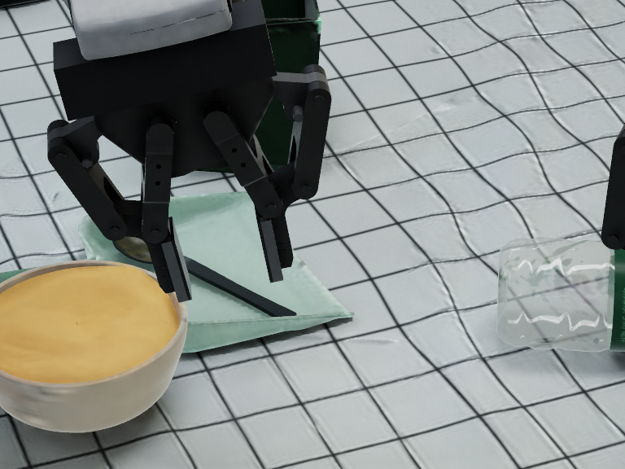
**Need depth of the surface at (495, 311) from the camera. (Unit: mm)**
approximately 1223mm

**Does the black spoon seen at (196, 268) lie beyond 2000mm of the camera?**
no

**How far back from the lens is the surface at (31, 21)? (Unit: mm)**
approximately 1545mm

